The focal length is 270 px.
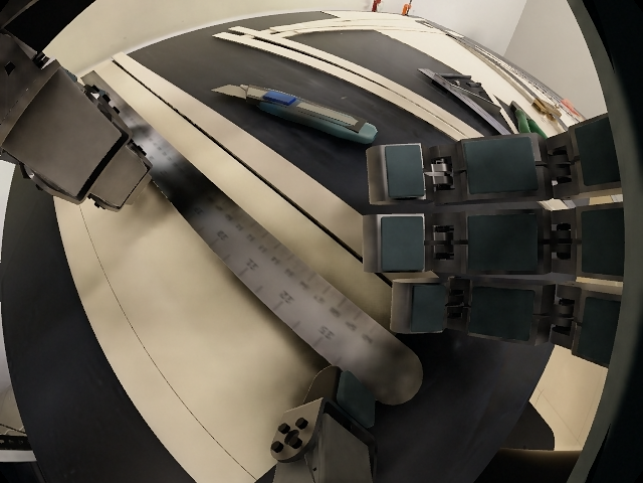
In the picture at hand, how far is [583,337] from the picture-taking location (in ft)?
0.205

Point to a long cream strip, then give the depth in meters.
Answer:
(353, 79), 0.281 meters

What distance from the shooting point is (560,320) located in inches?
3.18

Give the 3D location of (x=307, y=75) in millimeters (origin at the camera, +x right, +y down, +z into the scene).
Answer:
(-16, -197, 283)

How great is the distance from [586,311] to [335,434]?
10.0 centimetres

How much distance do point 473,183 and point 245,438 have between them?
0.488 feet

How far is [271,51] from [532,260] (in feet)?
1.279

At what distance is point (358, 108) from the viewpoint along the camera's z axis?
0.822 ft

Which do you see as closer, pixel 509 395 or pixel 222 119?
pixel 509 395

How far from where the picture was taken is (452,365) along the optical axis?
0.421ft

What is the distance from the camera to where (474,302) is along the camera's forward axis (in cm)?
10.8

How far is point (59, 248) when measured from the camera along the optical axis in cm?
13.6

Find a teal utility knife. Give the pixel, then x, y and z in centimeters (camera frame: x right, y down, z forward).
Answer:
(279,108), at (-3.6, -11.6, 21.6)

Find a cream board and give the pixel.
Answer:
(185, 432)

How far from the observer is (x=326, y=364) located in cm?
12.2

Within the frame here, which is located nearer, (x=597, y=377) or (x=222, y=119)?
(x=222, y=119)

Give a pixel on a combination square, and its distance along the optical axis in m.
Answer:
(464, 83), 0.331 m

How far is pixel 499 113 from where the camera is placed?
12.28 inches

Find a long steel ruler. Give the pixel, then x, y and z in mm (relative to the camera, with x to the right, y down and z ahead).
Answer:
[273,284], at (-23, 21, 131)

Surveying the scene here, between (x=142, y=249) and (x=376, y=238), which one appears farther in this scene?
(x=142, y=249)

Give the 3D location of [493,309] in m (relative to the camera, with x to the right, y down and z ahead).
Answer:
(0.076, 0.030, 0.100)

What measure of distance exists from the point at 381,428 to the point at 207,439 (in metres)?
0.084
